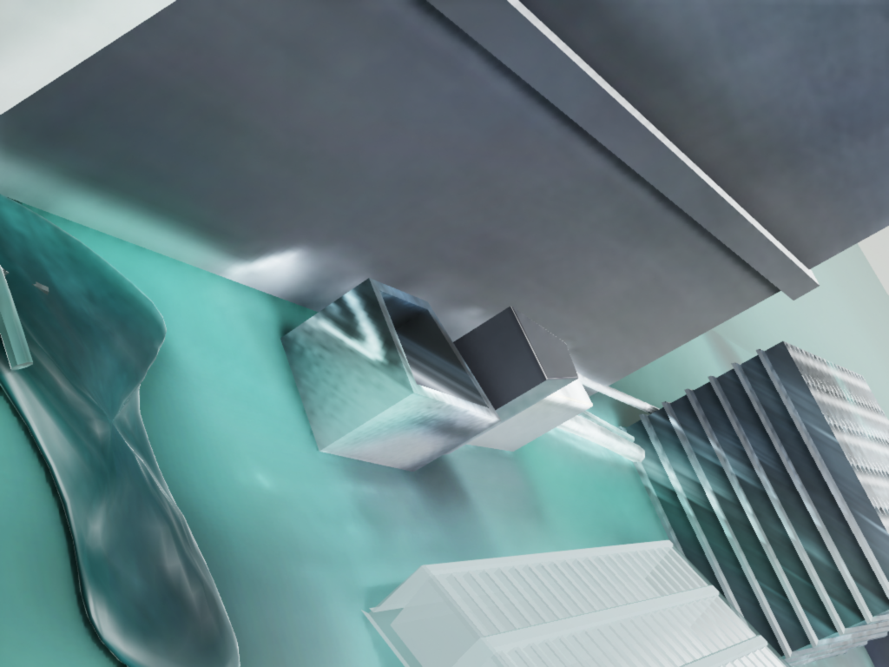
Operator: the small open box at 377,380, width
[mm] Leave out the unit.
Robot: 76
